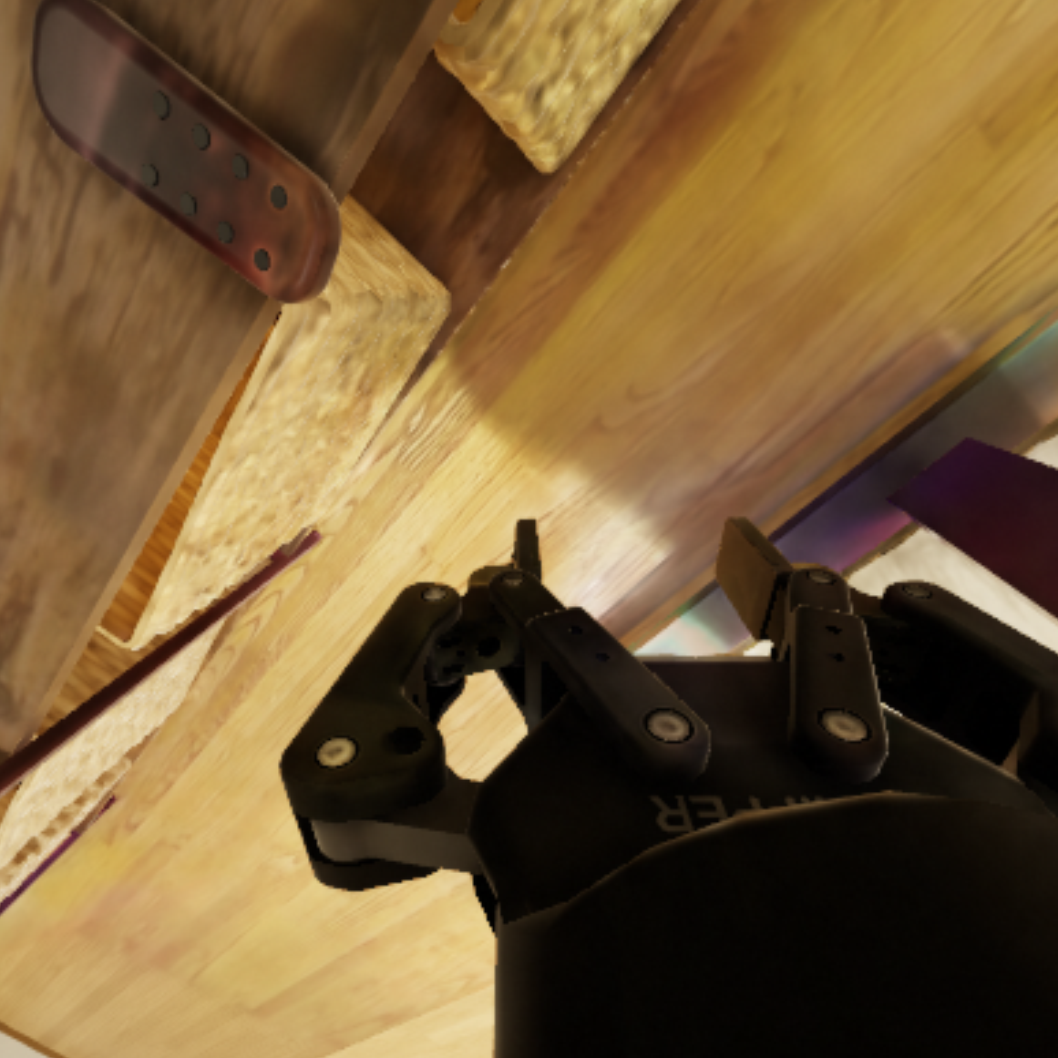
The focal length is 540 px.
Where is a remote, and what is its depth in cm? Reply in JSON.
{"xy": [168, 140], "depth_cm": 18.0}
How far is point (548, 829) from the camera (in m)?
0.071
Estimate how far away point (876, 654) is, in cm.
12.3
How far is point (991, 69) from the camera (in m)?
0.465
